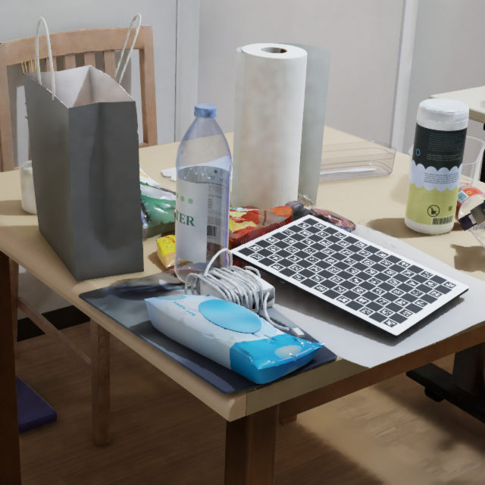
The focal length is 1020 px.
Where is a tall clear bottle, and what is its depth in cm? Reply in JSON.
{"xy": [200, 204], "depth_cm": 143.0}
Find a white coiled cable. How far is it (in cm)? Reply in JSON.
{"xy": [217, 284], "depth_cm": 139.6}
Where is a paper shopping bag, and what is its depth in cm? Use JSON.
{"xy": [79, 145], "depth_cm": 142.4}
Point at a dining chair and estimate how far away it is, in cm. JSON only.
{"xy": [96, 368], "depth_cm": 235.9}
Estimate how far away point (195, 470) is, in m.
2.37
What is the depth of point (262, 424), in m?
1.31
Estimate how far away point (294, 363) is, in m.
1.25
